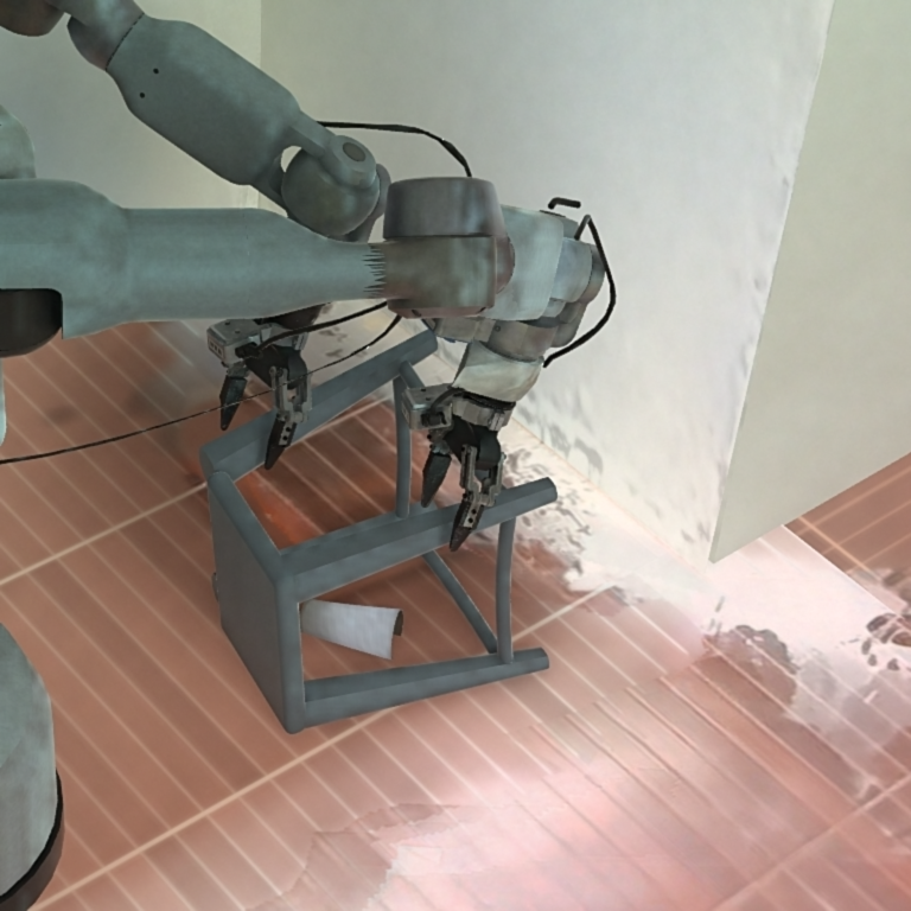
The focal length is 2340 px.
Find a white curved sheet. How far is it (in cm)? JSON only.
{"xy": [354, 634], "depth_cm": 253.8}
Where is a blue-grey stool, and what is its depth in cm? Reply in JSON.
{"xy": [269, 606], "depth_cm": 233.1}
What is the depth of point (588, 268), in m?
2.224
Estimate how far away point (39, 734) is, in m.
2.129
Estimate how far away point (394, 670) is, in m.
2.484
